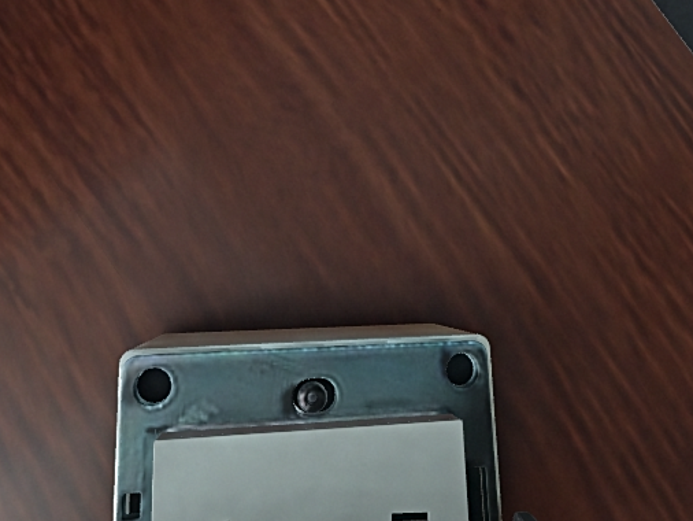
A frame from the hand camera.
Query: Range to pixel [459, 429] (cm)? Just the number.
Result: 11.0
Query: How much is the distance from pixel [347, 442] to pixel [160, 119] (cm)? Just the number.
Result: 10.6
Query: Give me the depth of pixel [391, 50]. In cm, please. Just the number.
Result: 15.4
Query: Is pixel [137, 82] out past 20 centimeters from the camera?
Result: No
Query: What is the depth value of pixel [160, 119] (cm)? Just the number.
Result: 14.0
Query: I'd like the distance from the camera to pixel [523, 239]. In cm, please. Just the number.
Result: 15.9
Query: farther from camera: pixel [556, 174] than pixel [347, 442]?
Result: Yes
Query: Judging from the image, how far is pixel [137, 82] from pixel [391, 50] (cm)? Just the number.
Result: 8.3
